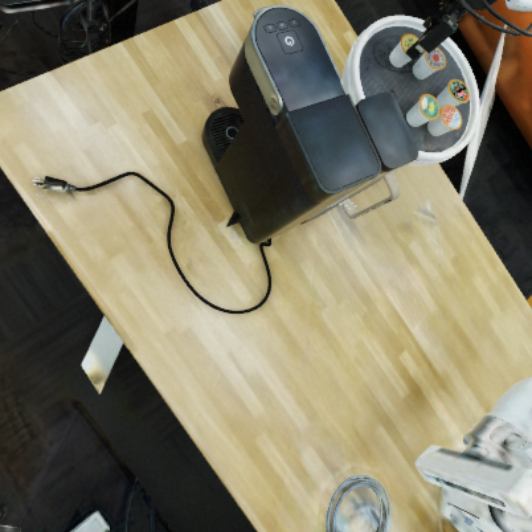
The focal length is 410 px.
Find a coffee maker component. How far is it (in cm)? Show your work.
Pixel: (388, 146)
Endpoints: (373, 95), (402, 166)
Size in pixels = sqrt((402 - 373)^2 + (166 - 95)^2) = 77 px
Actual size: about 12.1 cm
Depth = focal length * actual size / size in pixels = 410 * 12.1 / 77 = 64.4 cm
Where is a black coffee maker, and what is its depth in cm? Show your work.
Pixel: (273, 195)
Endpoints: (238, 53), (315, 218)
Size in pixels = sqrt((315 - 238)^2 + (218 - 53)^2) = 182 px
Actual size: about 30.0 cm
Depth = focal length * actual size / size in pixels = 410 * 30.0 / 182 = 67.6 cm
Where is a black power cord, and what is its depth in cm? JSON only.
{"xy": [58, 187], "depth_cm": 75.6}
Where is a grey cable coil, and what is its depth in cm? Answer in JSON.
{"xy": [340, 487], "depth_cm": 84.9}
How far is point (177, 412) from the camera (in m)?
0.78
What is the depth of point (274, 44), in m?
0.60
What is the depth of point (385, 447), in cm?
90.5
